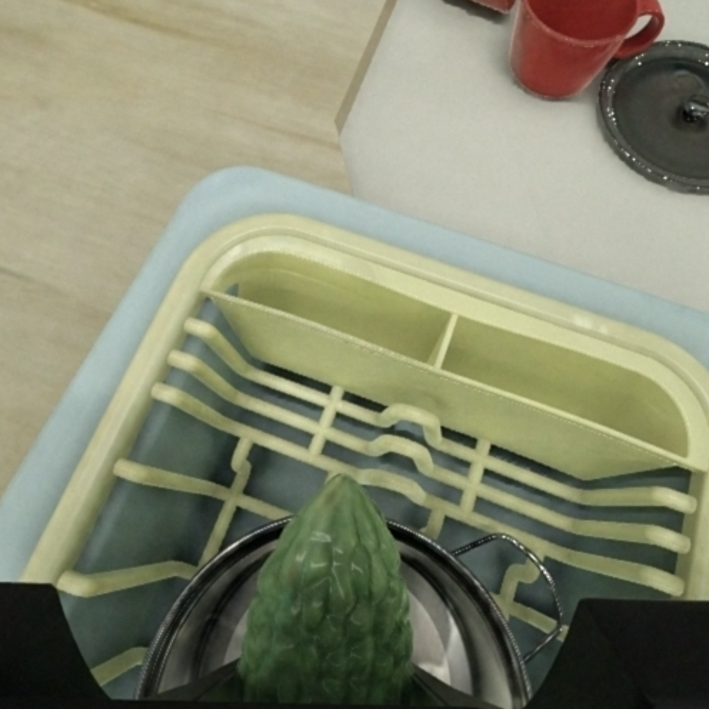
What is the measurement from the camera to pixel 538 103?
0.278 m

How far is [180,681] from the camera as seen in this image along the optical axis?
0.151 meters

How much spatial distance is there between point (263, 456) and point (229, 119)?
17.4 cm

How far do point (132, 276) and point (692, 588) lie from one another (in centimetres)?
22.6

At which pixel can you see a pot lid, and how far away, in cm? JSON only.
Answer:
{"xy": [683, 86], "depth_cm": 27.9}

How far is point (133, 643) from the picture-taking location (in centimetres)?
16.3

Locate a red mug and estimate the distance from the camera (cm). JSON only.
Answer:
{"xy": [586, 12], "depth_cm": 27.3}

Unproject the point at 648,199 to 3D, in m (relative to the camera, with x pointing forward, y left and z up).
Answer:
(0.261, -0.150, 0.079)

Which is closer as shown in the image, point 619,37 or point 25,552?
point 25,552

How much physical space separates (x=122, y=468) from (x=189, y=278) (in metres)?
0.048

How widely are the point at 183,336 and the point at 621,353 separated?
0.109m

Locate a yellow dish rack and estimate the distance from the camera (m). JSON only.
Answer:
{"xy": [472, 370], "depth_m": 0.159}

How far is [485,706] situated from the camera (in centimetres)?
9.4

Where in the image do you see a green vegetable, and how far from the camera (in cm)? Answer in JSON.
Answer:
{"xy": [326, 633], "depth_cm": 10.7}

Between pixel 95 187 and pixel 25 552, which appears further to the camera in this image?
pixel 95 187

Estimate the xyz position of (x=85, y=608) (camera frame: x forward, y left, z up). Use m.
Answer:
(0.123, 0.063, -0.059)

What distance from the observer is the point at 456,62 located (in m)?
0.285

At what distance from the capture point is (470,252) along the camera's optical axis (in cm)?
14.3

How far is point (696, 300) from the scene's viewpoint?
24.6 cm

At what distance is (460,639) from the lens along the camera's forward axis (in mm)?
163

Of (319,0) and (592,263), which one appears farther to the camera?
(319,0)
